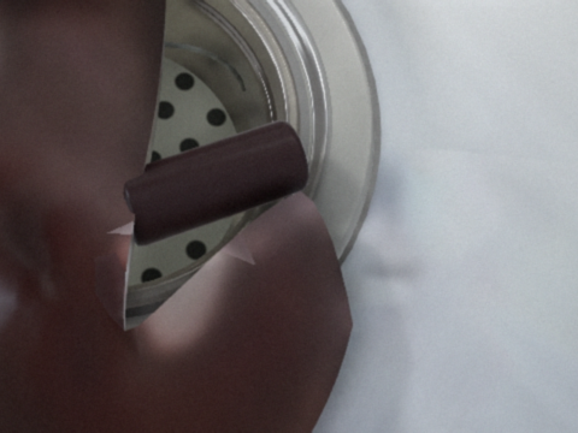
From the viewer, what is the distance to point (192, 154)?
166mm

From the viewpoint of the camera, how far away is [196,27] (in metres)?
0.207

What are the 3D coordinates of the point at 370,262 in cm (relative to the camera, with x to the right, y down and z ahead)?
(1.6, 0.9, 17.9)

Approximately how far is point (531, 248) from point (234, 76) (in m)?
0.077

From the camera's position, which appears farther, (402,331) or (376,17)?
(376,17)

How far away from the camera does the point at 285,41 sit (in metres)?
0.194

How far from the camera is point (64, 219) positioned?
15.5 cm

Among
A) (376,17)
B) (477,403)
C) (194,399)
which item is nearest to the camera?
(194,399)

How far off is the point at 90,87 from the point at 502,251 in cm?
8.5

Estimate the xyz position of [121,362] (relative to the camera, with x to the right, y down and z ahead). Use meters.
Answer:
(-0.027, 0.024, 0.149)

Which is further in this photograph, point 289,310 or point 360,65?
point 360,65

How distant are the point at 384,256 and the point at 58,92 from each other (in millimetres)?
68

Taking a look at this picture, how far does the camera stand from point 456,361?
173 millimetres

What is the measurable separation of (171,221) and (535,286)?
0.073 metres

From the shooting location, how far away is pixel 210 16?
20.0 centimetres

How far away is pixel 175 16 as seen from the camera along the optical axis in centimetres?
20.7

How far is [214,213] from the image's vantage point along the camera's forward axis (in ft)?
0.545

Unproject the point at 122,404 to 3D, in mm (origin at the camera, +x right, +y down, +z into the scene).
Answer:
(-26, 30, 147)

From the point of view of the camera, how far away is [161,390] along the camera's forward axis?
15.0 centimetres

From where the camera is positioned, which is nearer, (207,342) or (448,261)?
(207,342)

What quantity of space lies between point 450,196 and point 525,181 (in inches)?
0.65

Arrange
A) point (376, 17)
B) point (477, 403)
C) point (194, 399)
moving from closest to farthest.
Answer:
point (194, 399)
point (477, 403)
point (376, 17)

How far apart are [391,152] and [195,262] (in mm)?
46
